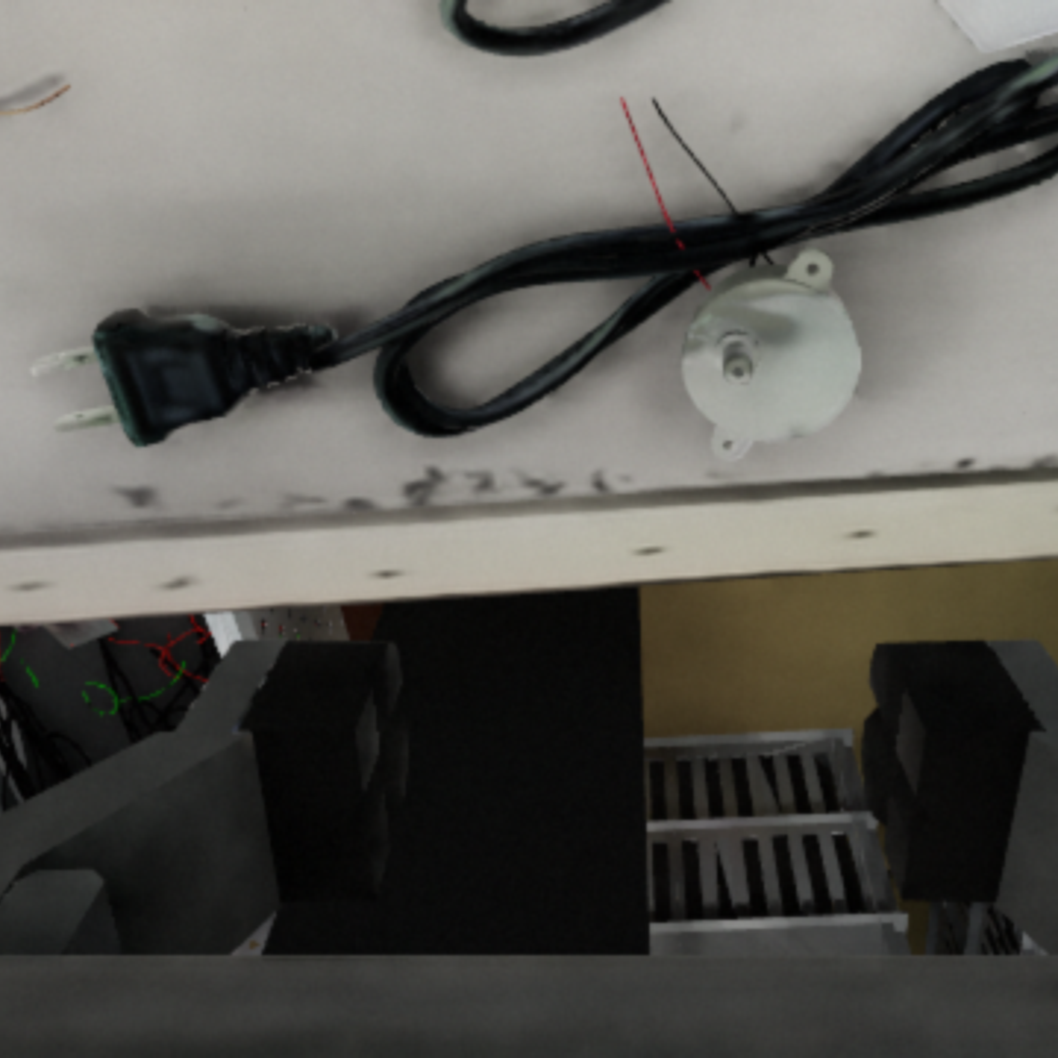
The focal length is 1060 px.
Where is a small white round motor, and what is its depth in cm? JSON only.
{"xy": [765, 348], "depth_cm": 20.5}
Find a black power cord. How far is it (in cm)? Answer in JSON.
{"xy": [168, 368], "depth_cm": 22.0}
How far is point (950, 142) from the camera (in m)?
0.196
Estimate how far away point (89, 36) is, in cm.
20.3
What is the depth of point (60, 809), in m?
0.074
